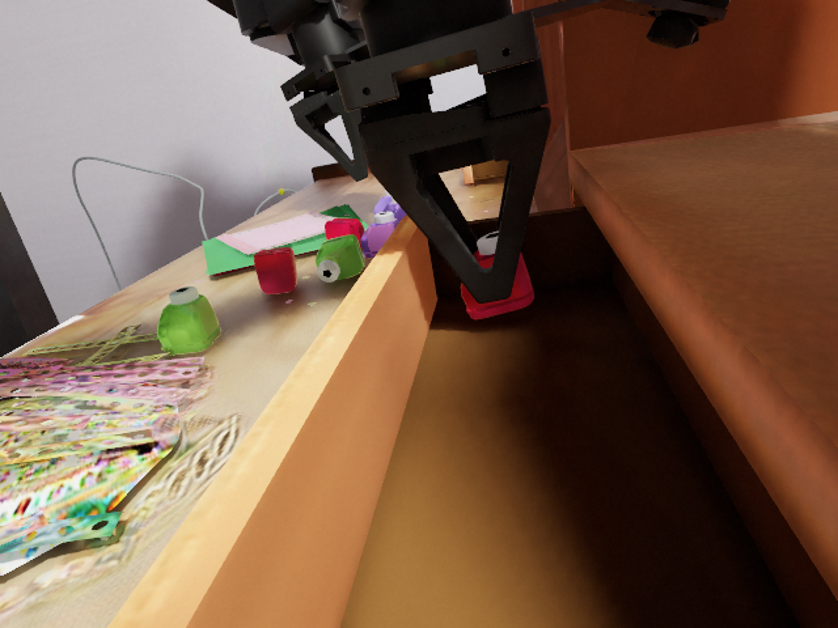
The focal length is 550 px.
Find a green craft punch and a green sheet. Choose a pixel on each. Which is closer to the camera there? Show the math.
Green craft punch: pixel (334, 257), depth ≈ 38.1 cm
Green sheet: pixel (214, 250), depth ≈ 52.6 cm
Compare the depths: 38.1 < 52.6
Answer: green craft punch
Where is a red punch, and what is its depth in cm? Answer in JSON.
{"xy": [519, 301], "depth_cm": 23.6}
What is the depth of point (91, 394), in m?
0.246
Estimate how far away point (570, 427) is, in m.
0.173
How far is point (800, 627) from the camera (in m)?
0.103
